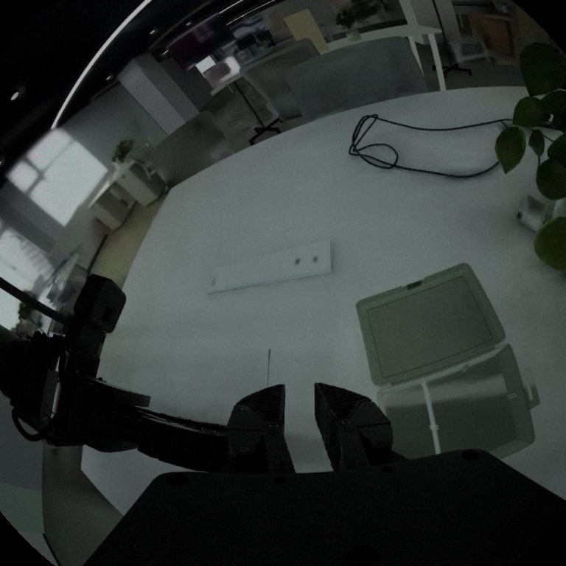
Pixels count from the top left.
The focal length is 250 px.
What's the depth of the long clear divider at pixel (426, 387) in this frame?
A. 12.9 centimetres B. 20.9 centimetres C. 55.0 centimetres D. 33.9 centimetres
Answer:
B. 20.9 centimetres
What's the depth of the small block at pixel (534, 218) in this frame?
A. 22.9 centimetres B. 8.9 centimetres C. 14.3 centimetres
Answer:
A. 22.9 centimetres
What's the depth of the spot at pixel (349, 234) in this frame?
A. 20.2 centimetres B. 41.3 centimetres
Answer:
B. 41.3 centimetres
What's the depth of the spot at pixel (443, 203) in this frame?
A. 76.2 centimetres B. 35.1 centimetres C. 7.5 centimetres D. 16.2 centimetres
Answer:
B. 35.1 centimetres
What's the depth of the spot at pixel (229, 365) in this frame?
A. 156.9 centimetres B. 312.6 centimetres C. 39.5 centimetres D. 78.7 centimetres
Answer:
C. 39.5 centimetres
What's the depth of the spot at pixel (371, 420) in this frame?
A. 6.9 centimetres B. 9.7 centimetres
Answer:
B. 9.7 centimetres
